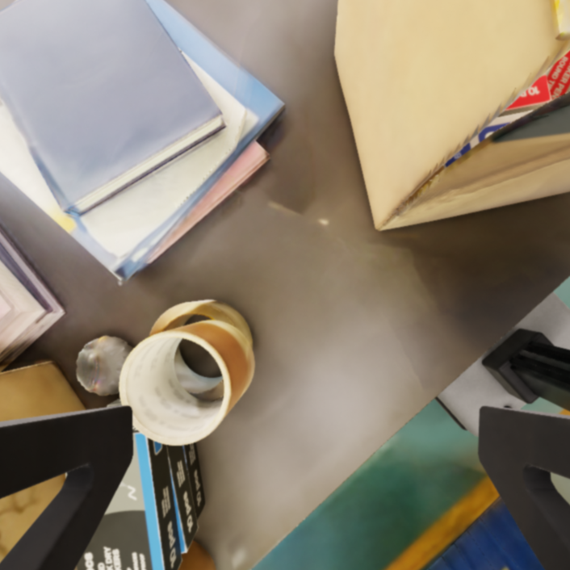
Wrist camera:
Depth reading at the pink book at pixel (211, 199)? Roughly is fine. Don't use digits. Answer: thirty-four centimetres
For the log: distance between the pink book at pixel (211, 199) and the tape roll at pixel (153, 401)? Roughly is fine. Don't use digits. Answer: twenty-one centimetres
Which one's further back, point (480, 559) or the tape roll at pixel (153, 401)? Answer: point (480, 559)
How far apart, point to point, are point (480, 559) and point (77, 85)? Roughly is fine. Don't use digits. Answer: one hundred fifty-three centimetres
